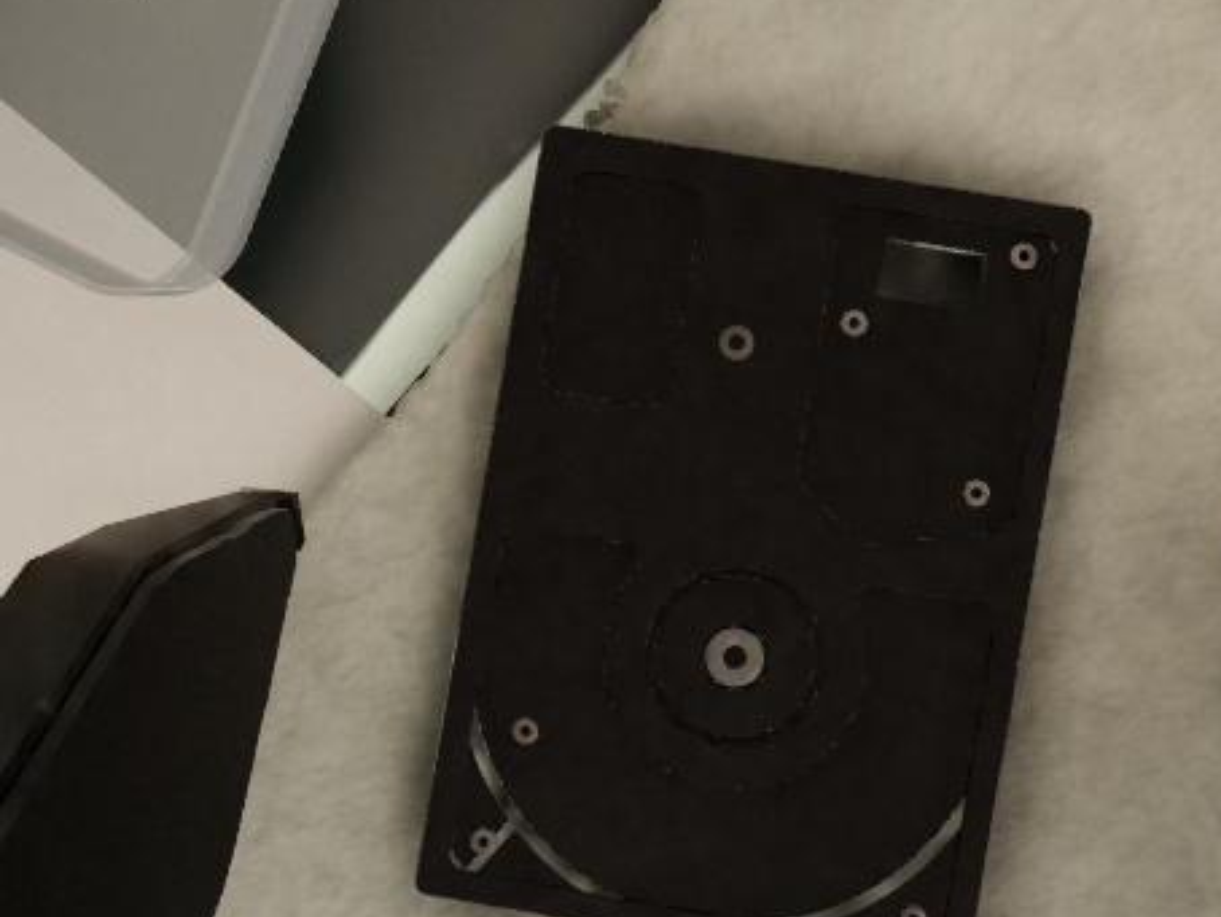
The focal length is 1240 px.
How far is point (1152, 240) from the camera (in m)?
0.159
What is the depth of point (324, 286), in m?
0.175
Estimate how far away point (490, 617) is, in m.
0.156
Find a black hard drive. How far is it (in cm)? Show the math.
Pixel: (625, 646)
Opposite edges: (479, 509), (1029, 601)
Apparent size = √((1029 − 479)² + (601 − 509)²) = 558 px
Physical size ≈ 6.9 cm
Distance from the camera = focal length × physical size / apparent size = 1240 × 6.9 / 558 = 15.3 cm
